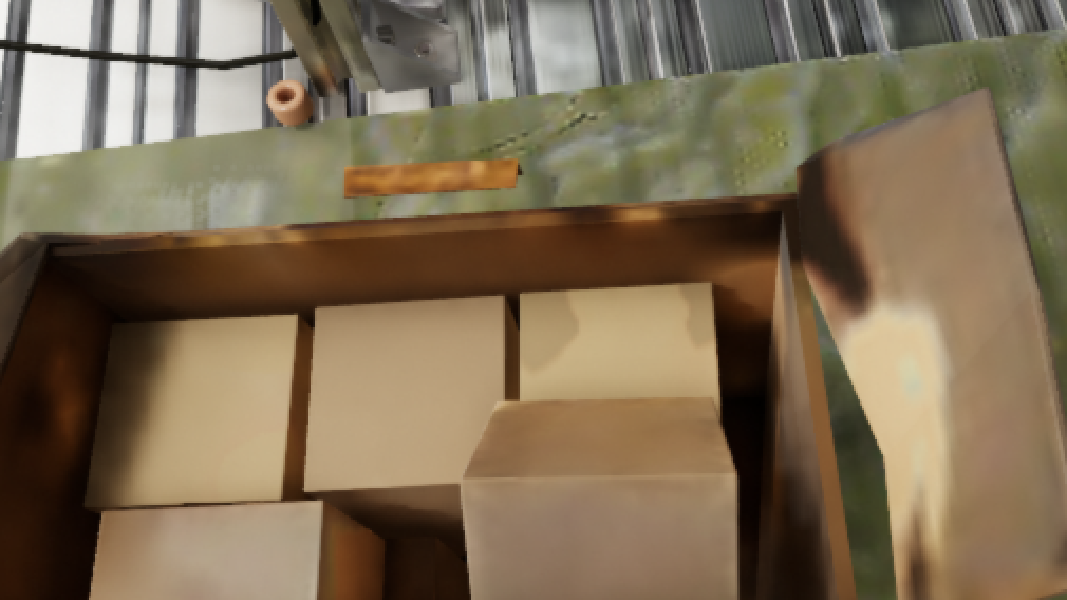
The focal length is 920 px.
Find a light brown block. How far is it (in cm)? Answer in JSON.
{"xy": [558, 575], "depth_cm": 19.5}
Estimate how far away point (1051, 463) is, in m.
0.171
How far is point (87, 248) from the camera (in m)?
0.242
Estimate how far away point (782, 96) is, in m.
0.413
